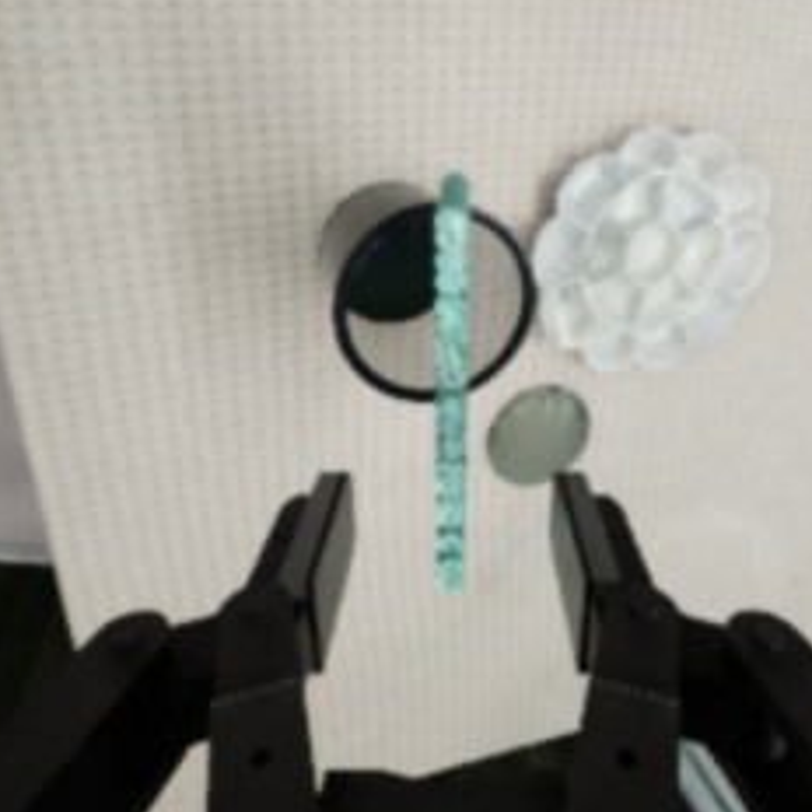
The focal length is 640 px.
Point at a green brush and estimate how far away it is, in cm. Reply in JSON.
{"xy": [446, 281], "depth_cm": 16.7}
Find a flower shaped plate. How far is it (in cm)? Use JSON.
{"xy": [628, 292], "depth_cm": 41.9}
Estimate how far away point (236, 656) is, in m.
0.097
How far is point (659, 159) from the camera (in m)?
0.389
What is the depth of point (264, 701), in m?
0.084
